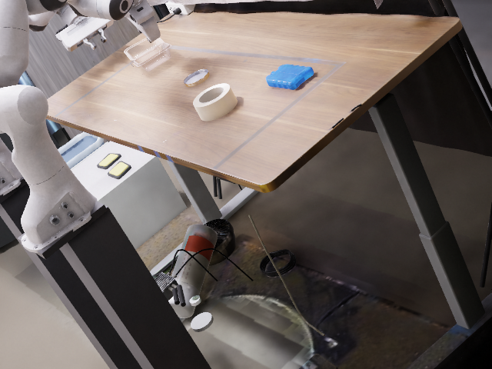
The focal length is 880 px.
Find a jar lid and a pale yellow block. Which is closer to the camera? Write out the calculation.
Jar lid: pixel (194, 80), depth ≈ 274.7 cm
Pale yellow block: pixel (108, 161), depth ≈ 395.4 cm
Depths: 274.7 < 395.4
Closer: jar lid
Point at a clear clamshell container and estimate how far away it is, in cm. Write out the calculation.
Position in the image: (152, 52)
Edge pixels: (133, 63), (167, 42)
Span in pixels = √((167 - 133)² + (63 - 42)²) = 40 px
True span ≈ 14.4 cm
Depth = focal length × true span / span in pixels = 880 × 14.4 / 40 = 316.8 cm
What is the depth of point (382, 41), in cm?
237.9
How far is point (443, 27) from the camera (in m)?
2.287
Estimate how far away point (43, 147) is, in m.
2.174
